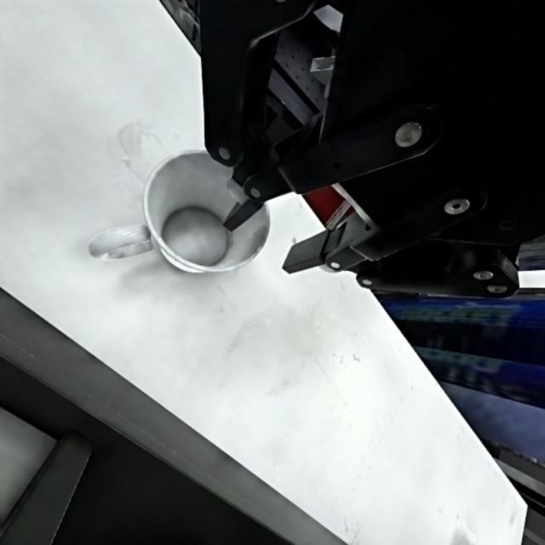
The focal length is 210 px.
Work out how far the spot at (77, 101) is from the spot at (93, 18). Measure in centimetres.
about 7.4cm
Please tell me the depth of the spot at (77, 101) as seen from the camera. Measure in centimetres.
about 16.2cm
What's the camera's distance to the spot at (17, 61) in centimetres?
about 14.8cm
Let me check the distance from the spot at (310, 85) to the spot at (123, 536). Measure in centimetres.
about 59.0cm
